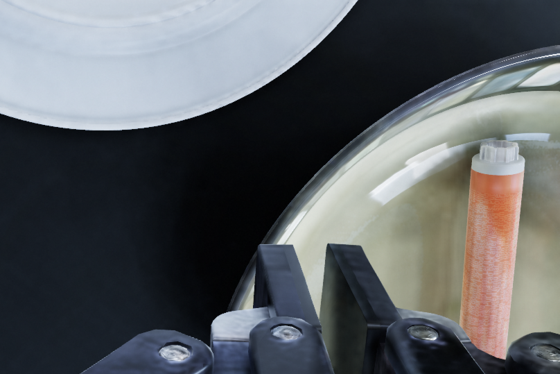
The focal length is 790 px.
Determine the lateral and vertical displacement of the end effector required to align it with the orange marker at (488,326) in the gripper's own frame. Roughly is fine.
right: 8 cm, then down: 5 cm
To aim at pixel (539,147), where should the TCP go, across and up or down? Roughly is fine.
right: 9 cm, then up: 0 cm
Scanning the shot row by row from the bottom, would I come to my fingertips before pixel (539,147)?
yes
